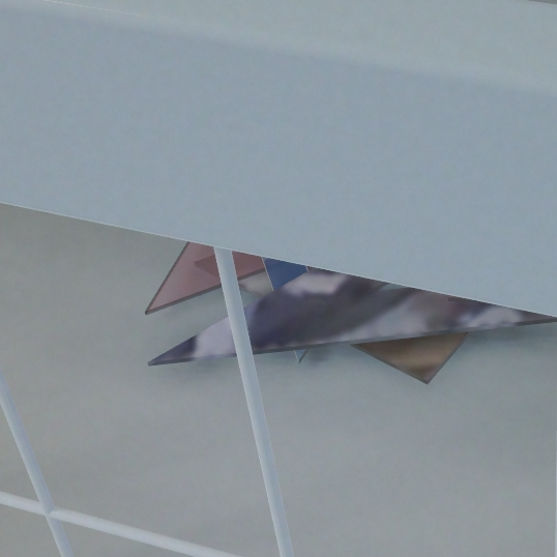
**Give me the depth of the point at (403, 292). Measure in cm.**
In camera coordinates, the point at (403, 292) has a depth of 43.3 cm.

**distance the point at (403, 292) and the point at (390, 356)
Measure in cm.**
The real-world distance between the point at (403, 292) and the point at (390, 356) is approximately 1.8 cm.

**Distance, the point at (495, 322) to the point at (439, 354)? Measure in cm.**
The point at (495, 322) and the point at (439, 354) sit about 1.6 cm from each other.

